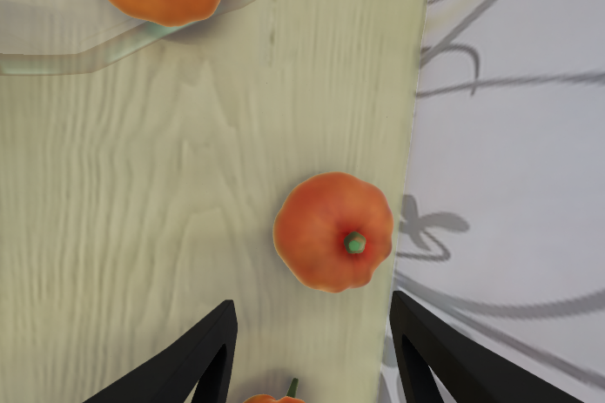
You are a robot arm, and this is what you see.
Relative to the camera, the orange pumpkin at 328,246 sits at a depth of 7.1 inches.
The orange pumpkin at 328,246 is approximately 3.0 inches in width.
